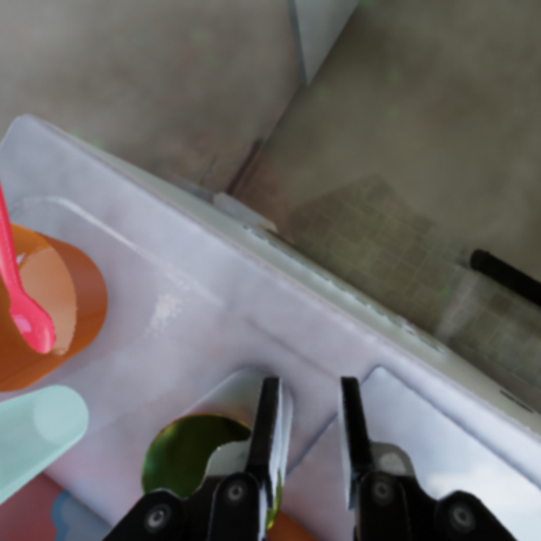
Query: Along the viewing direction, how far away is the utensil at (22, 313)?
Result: about 27.8 centimetres
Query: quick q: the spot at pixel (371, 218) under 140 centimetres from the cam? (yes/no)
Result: yes
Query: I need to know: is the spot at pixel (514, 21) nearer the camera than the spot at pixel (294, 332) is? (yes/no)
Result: no
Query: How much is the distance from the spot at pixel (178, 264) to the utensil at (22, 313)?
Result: about 12.8 centimetres
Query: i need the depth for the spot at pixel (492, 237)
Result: about 101.8 centimetres
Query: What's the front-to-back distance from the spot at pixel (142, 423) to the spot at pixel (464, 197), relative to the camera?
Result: about 75.7 centimetres
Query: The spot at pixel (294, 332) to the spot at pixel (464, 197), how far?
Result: about 107.9 centimetres
